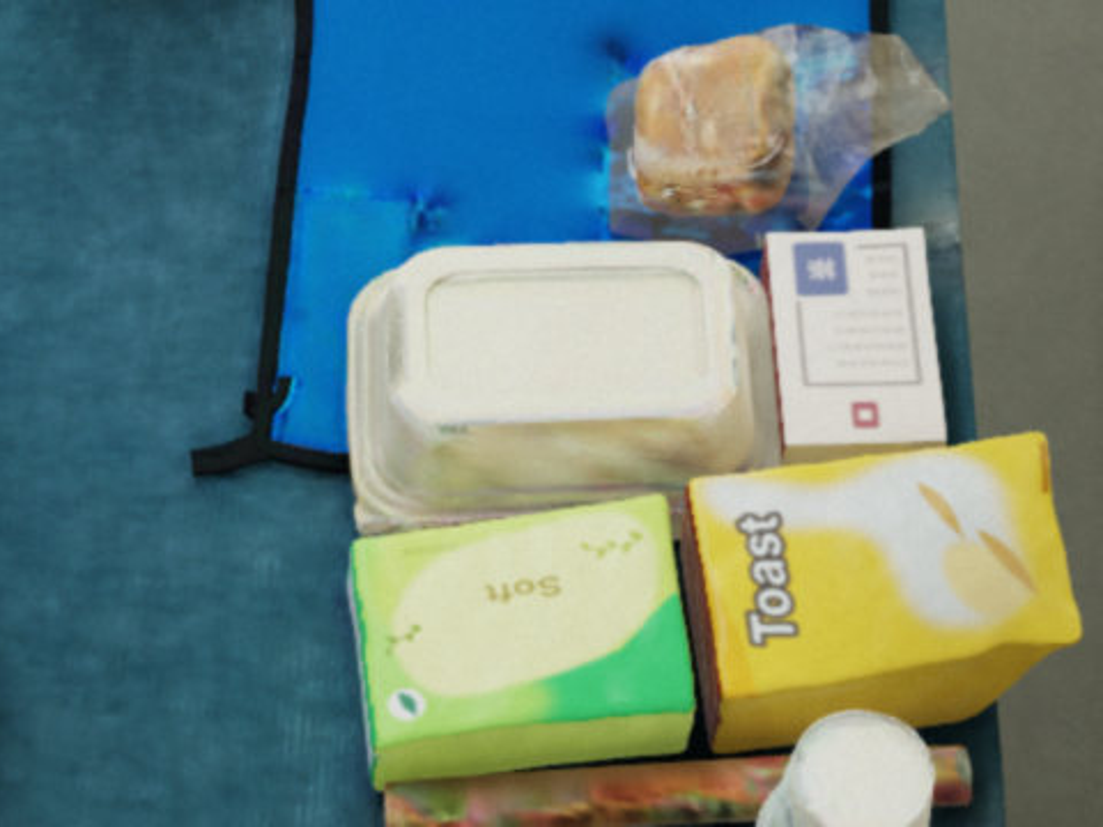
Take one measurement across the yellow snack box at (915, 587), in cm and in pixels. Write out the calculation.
True size ≈ 15.6 cm
Edge pixels: (689, 619), (1065, 567)
Size in pixels = √((1065 - 689)² + (619 - 567)²) = 380 px
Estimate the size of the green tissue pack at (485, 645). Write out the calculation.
True size ≈ 13.4 cm
Edge pixels: (358, 661), (684, 621)
Size in pixels = √((684 - 358)² + (661 - 621)²) = 328 px
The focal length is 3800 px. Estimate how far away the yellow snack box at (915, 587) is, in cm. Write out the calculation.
Depth = focal length · true size / size in pixels = 3800 · 15.6 / 380 = 156.0 cm
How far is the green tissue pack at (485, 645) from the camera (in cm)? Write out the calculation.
Depth = focal length · true size / size in pixels = 3800 · 13.4 / 328 = 155.2 cm
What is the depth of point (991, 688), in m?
1.58
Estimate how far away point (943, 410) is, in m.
1.63
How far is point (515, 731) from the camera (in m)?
1.54
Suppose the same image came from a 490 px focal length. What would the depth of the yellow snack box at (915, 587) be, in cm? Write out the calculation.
Depth = focal length · true size / size in pixels = 490 · 15.6 / 380 = 20.1 cm
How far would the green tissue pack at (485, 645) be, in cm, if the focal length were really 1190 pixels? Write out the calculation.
Depth = focal length · true size / size in pixels = 1190 · 13.4 / 328 = 48.6 cm
